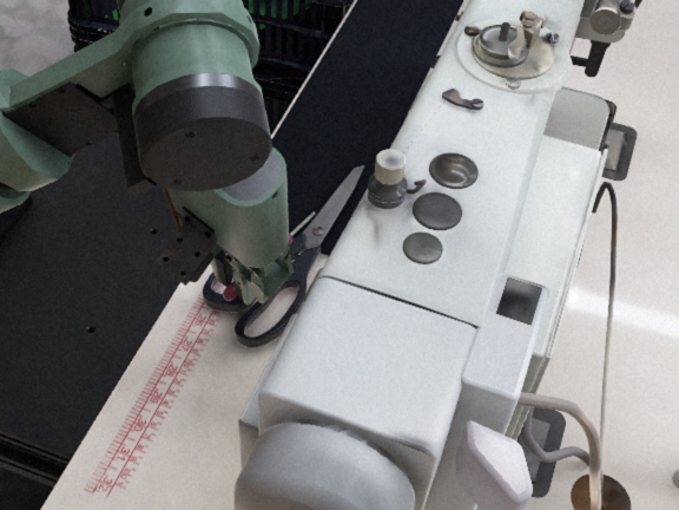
[INFO] the spot at 519,69 depth (from camera): 628 mm.
[INFO] the spot at 302,177 depth from viewpoint: 860 mm.
[INFO] distance camera to the spot at 155,161: 384 mm.
[INFO] the spot at 291,365 camera range: 479 mm.
[INFO] distant one of the spot at 544,111, the spot at 350,401: The spot at 544,111.
[INFO] dist the spot at 149,36 to the spot at 350,401: 201 mm.
